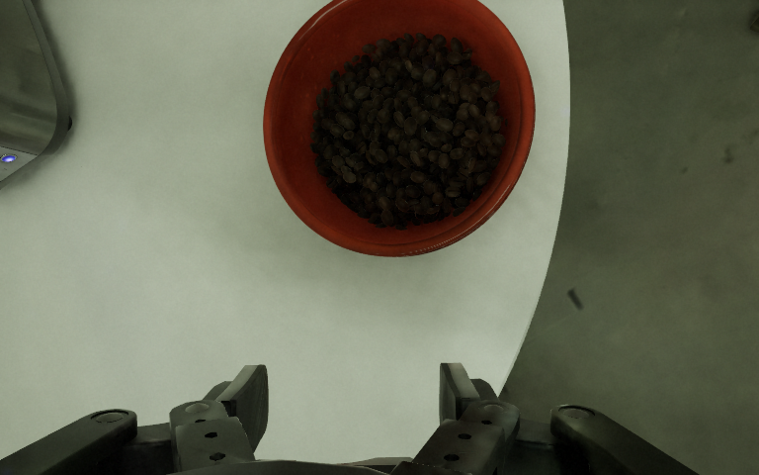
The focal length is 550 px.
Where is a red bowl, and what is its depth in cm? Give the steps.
Position in the image: (295, 92)
Edge pixels: (262, 128), (532, 128)
Span in the image = 532 − 262 = 270 px
Real span ≈ 16.4 cm
Depth = focal length × real span / span in the image = 550 × 16.4 / 270 = 33.4 cm
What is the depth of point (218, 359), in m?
0.431
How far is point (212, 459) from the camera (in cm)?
9.6
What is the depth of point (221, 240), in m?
0.431
